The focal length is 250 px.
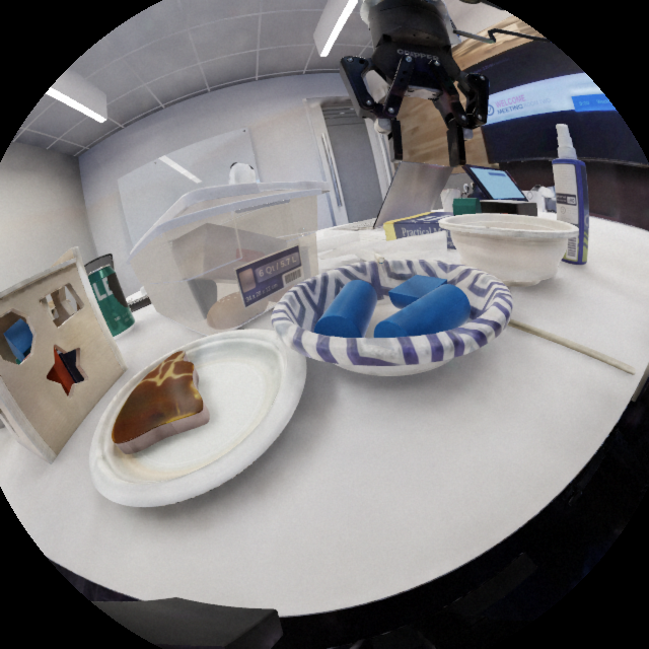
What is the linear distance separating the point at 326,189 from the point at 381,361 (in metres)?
0.265

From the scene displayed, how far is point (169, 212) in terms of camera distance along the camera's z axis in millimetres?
182

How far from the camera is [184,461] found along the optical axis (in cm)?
9.5

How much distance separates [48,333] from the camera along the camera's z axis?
11.4cm

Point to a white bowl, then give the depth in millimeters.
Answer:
(486,240), 171 millimeters

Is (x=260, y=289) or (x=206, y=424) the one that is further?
(x=260, y=289)

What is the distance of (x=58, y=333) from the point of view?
0.410 feet

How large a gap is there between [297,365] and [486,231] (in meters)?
0.171

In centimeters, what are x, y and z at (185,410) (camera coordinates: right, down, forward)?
(-7.6, 4.6, 11.6)

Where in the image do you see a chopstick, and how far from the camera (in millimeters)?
[585, 350], 90 millimeters

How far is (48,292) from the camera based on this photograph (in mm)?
116

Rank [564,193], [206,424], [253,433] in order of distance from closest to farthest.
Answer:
[253,433] → [206,424] → [564,193]

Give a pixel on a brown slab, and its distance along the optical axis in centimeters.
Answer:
[173, 408], 11.7 centimeters

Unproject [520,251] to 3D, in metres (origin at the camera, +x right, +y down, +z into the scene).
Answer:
(0.158, -0.059, 0.152)

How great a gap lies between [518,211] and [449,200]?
0.526 m

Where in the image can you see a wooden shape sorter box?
(89, 323)

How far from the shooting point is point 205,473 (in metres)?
0.074

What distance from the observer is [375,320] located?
0.189 metres

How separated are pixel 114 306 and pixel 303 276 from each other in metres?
0.322

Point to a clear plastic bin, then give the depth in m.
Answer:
(230, 285), 0.214 m

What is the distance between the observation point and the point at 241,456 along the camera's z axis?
8.1cm

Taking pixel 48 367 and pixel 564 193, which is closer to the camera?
pixel 48 367
